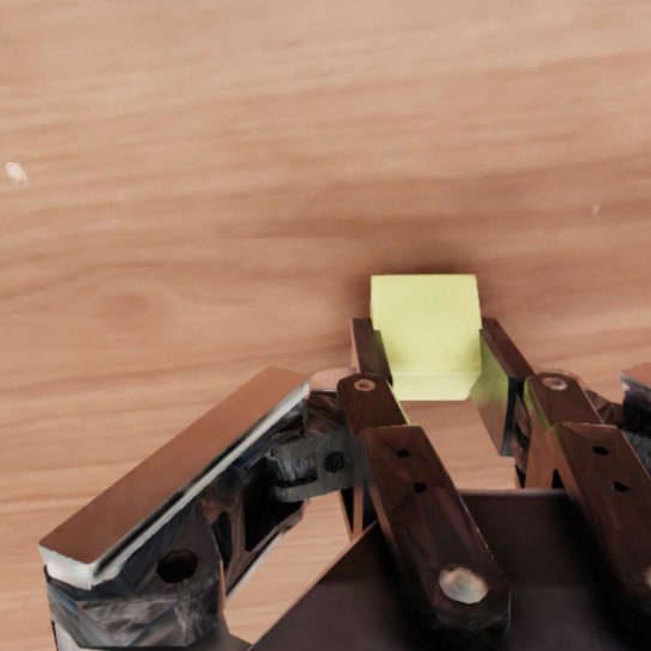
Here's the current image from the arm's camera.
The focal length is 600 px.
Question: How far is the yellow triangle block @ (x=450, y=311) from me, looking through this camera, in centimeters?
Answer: 16cm.

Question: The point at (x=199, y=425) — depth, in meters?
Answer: 0.11m.

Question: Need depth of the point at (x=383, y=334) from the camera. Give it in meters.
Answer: 0.16m.

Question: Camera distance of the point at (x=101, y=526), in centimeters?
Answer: 8cm.

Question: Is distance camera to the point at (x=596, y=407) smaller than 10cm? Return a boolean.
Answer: False

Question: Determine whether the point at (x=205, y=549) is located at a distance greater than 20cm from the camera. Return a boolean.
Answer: False

